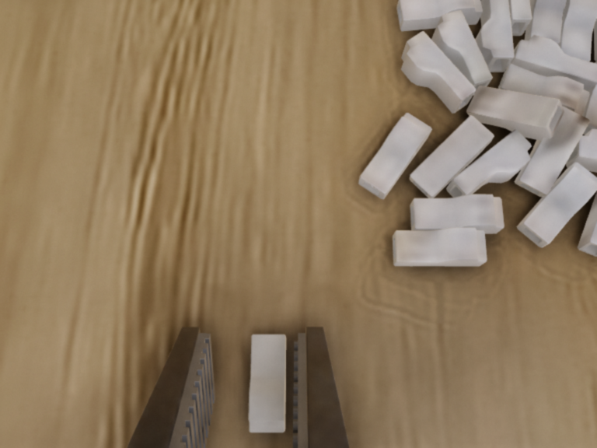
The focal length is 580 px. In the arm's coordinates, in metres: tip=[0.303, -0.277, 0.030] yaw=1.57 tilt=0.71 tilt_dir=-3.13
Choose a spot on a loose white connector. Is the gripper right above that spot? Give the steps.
Loose white connector: at (428, 175)
Where the gripper would land: (255, 371)
Gap right in the picture ~ 0.052 m
Gap up in the picture ~ 0.059 m
Picture right, in the arm's axes = (cos(yaw), sin(yaw)) = (cos(1.57), sin(1.57)) = (0.001, 1.000)
Picture up, in the arm's axes = (-sin(yaw), cos(yaw)) = (-1.000, 0.001)
Move = gap right * picture right + gap up * picture up = 0.052 * (0.001, 1.000) + 0.059 * (-1.000, 0.001) = (-0.059, 0.052) m
New position = tip + move = (0.303, -0.277) + (-0.059, 0.052) = (0.244, -0.225) m
Length of the move = sqrt((-0.059)**2 + 0.052**2) = 0.079 m
Lined up (within 0.02 m)? 0.079 >= 0.02, so no
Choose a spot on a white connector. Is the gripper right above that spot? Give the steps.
White connector: at (267, 353)
Where the gripper would land: (255, 371)
Gap right in the picture ~ 0.003 m
Gap up in the picture ~ 0.005 m
Picture right, in the arm's axes = (cos(yaw), sin(yaw)) = (cos(1.57), sin(1.57)) = (0.001, 1.000)
Picture up, in the arm's axes = (-sin(yaw), cos(yaw)) = (-1.000, 0.001)
Move = gap right * picture right + gap up * picture up = 0.003 * (0.001, 1.000) + 0.005 * (-1.000, 0.001) = (-0.005, 0.003) m
New position = tip + move = (0.303, -0.277) + (-0.005, 0.003) = (0.298, -0.274) m
Length of the move = sqrt((-0.005)**2 + 0.003**2) = 0.006 m
Lined up (within 0.02 m)? 0.006 < 0.02, so yes
